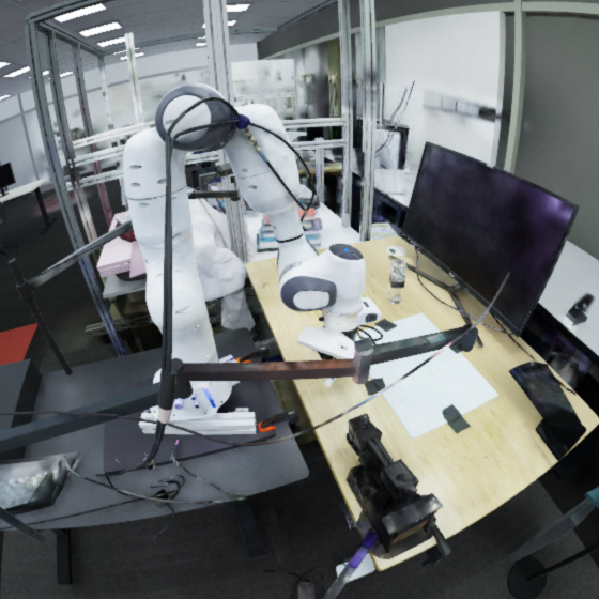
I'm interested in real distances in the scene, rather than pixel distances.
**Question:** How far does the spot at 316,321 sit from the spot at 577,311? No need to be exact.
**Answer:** 111 cm

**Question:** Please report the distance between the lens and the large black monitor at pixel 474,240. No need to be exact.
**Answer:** 106 cm

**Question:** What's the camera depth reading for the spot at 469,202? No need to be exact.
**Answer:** 107 cm

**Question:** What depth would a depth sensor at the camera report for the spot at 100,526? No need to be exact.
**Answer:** 112 cm

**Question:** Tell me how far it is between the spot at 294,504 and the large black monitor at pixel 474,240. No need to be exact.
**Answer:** 126 cm

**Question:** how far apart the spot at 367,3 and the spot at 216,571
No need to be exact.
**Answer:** 234 cm

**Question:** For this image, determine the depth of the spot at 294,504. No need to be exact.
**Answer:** 129 cm

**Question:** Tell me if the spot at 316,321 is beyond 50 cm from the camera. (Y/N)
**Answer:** Y

